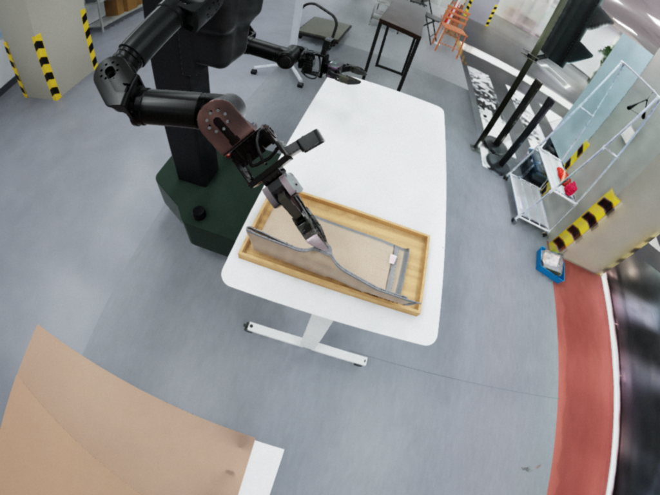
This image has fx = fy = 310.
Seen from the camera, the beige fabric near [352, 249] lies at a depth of 0.85 m.
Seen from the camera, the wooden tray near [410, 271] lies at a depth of 0.85 m.
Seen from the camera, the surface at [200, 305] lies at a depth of 1.47 m.
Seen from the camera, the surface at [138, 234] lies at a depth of 1.58 m.
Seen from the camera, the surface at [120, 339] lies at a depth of 1.27 m.
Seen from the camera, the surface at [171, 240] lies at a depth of 1.61 m.
